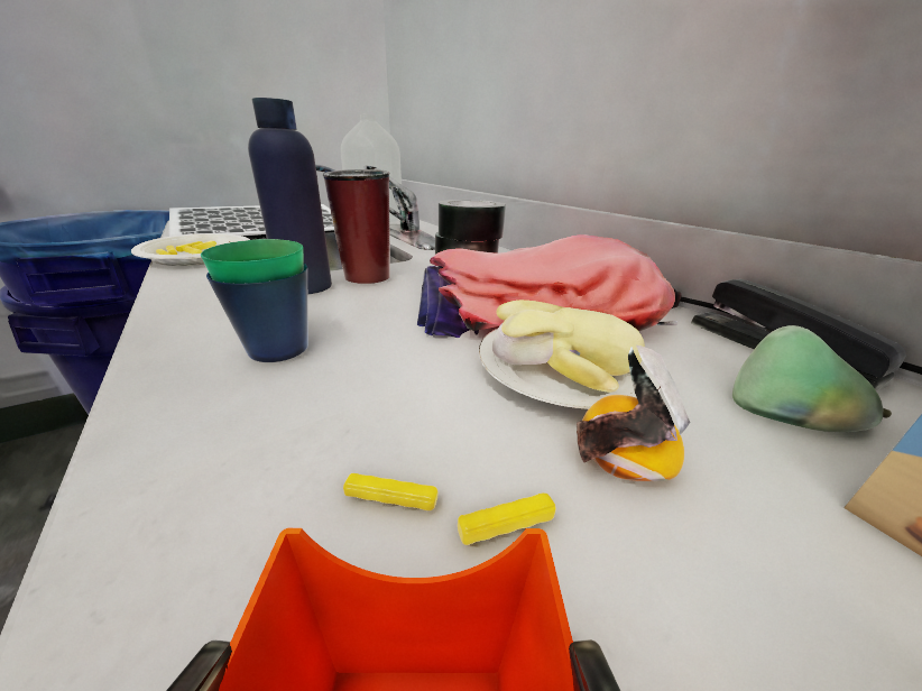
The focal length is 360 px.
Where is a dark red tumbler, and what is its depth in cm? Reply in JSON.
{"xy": [370, 219], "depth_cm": 49.3}
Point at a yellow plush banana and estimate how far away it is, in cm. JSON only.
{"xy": [565, 337], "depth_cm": 29.5}
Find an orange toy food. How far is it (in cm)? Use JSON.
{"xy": [621, 424], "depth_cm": 20.9}
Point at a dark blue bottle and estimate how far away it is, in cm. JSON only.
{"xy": [285, 212], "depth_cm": 44.0}
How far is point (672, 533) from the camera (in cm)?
19.4
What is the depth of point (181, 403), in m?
0.281
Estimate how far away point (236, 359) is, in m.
0.340
